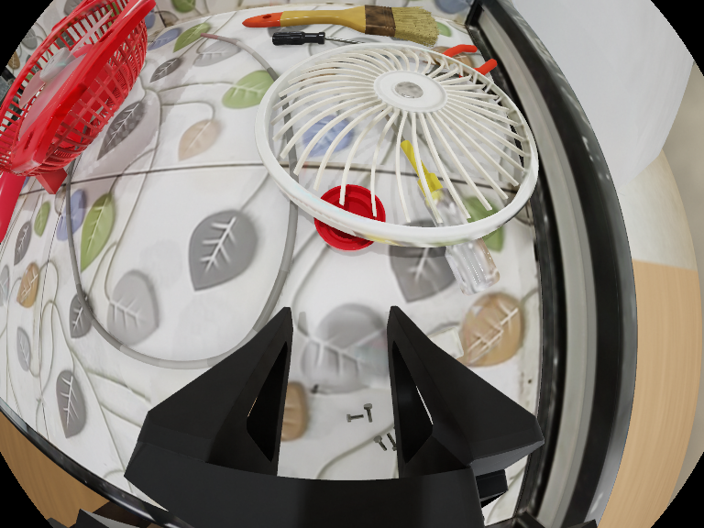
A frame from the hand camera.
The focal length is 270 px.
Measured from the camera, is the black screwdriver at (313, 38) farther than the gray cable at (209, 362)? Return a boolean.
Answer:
True
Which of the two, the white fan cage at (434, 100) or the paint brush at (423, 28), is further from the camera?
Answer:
The paint brush is deeper.
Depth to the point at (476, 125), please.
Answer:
140 mm, roughly.
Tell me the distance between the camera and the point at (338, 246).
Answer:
Depth: 146 mm.
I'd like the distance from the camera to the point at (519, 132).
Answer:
That's 161 mm.
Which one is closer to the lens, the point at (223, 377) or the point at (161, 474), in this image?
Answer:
I'd say the point at (161, 474).
